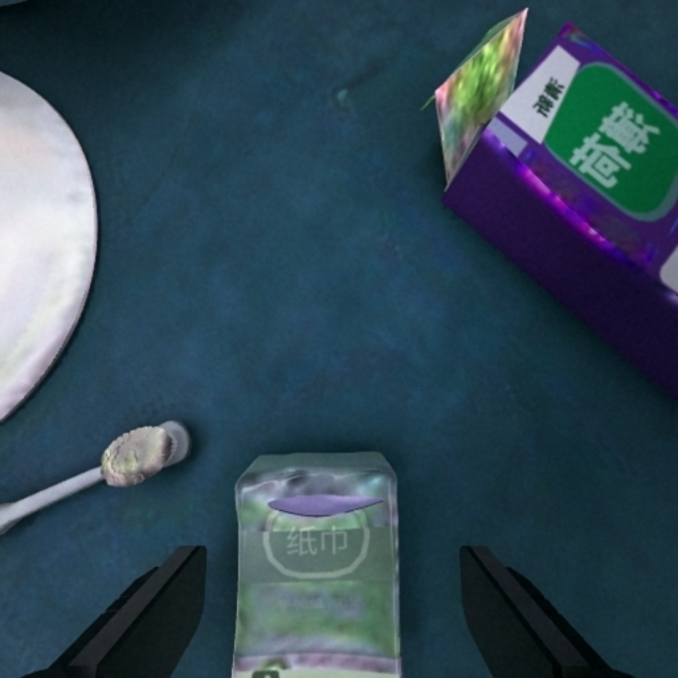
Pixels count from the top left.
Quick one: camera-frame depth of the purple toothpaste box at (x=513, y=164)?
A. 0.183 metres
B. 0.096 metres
B
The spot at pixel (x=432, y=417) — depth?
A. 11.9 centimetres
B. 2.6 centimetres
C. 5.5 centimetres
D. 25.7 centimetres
A
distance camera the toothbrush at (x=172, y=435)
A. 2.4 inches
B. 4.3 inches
B
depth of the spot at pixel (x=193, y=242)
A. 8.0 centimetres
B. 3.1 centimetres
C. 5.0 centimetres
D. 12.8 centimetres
D
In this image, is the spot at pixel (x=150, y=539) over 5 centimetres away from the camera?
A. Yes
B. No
A
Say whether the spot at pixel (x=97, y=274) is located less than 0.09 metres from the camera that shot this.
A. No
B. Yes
A
